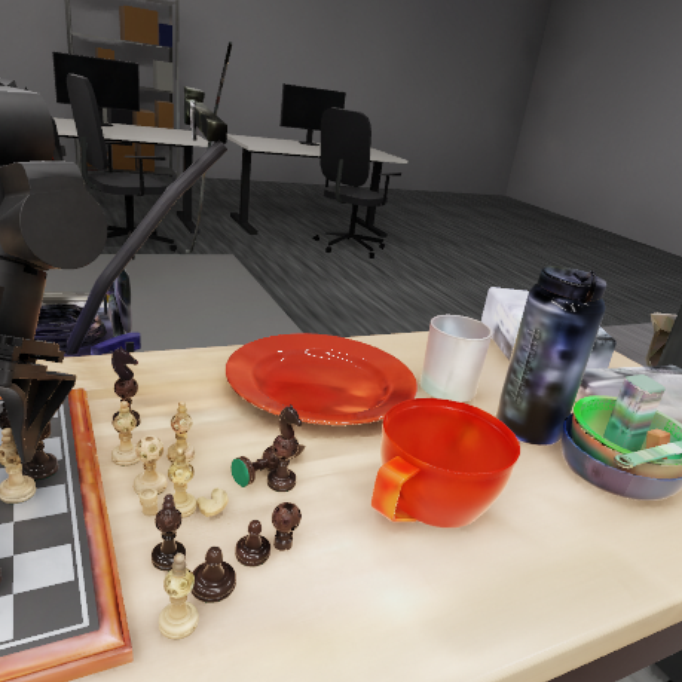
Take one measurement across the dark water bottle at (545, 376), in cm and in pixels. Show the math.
Actual size ≈ 19.1 cm
Opposite edges: (527, 443), (567, 297)
Apparent size = √((567 − 527)² + (443 − 297)²) = 151 px
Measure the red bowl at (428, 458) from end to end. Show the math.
Actual size ≈ 12.7 cm
Opposite edges: (380, 454), (512, 473)
Apparent size = √((512 − 380)² + (473 − 454)²) = 133 px
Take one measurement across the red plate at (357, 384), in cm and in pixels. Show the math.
Actual size ≈ 25.4 cm
Opposite edges: (226, 367), (417, 391)
Apparent size = √((417 − 226)² + (391 − 367)²) = 193 px
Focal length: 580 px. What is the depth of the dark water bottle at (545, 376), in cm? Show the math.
Depth = focal length × actual size ÷ apparent size = 580 × 19.1 ÷ 151 = 73.4 cm
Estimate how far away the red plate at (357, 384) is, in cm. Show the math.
Depth = focal length × actual size ÷ apparent size = 580 × 25.4 ÷ 193 = 76.3 cm
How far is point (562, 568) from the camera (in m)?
0.545
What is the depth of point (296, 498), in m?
0.583
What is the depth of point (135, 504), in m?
0.544
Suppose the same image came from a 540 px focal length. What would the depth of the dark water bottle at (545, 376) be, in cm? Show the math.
Depth = focal length × actual size ÷ apparent size = 540 × 19.1 ÷ 151 = 68.3 cm
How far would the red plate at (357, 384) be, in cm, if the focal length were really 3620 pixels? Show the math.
Depth = focal length × actual size ÷ apparent size = 3620 × 25.4 ÷ 193 = 476.4 cm
